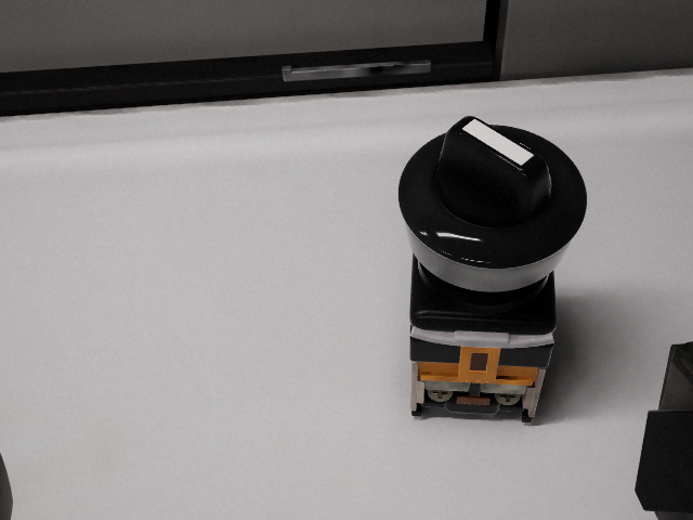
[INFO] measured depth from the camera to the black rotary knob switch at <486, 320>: 7.0 in
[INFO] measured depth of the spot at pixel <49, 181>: 10.2 in
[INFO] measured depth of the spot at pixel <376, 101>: 10.6 in
